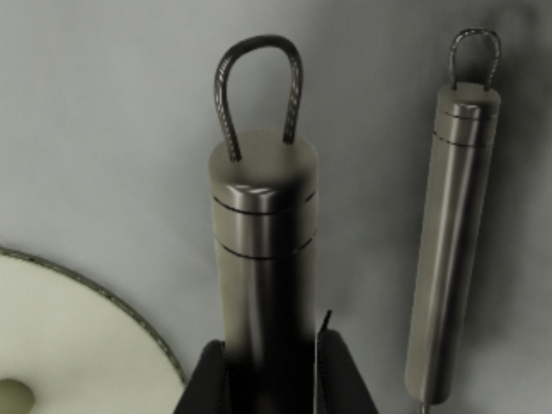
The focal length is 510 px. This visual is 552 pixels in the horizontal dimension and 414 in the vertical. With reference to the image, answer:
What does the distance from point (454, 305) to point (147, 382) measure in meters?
0.120

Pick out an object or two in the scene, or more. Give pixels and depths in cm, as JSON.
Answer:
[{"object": "steel kitchen utensil", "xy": [275, 394], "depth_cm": 8.9}]

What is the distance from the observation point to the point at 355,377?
8.7cm

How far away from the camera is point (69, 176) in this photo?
0.166 meters

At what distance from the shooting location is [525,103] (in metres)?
0.134

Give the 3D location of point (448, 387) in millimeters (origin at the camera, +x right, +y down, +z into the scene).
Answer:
(56, 55, 177)

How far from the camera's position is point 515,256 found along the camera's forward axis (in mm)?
164

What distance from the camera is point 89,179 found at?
0.165 meters

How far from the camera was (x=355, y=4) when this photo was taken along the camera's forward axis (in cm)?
12.4

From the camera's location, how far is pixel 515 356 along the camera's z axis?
0.616ft

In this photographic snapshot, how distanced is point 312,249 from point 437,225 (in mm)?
78

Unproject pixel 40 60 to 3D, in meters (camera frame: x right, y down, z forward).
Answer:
(-0.068, -0.043, 0.143)

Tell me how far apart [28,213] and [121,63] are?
0.220 ft

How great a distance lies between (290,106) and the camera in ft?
0.220
